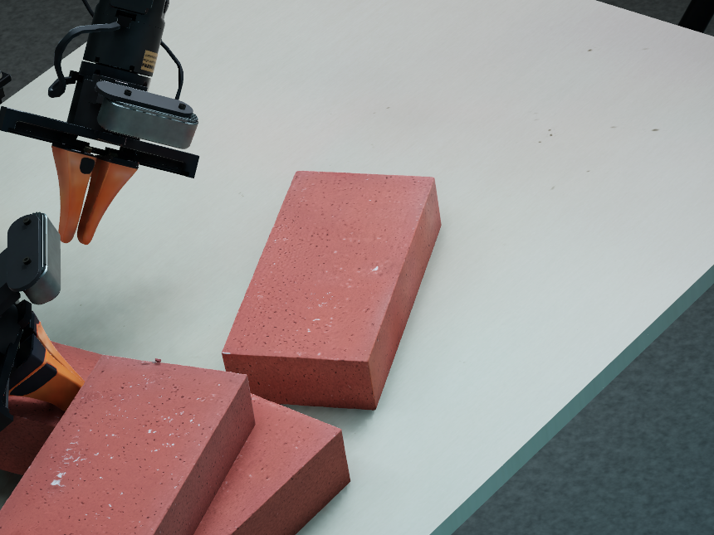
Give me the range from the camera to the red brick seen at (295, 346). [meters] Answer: The red brick seen at (295, 346) sits about 2.24m away.
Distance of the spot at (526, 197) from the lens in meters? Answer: Close to 2.44m.
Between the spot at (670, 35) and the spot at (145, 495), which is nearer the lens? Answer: The spot at (145, 495) is closer.
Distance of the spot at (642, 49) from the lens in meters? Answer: It's roughly 2.59m from the lens.
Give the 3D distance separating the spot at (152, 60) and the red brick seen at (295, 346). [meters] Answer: Roughly 0.27m in a straight line.
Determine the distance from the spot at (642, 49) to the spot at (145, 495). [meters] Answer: I'd say 0.76m.
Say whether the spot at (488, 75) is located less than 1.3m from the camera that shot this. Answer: No.
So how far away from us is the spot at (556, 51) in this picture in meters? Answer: 2.61m.
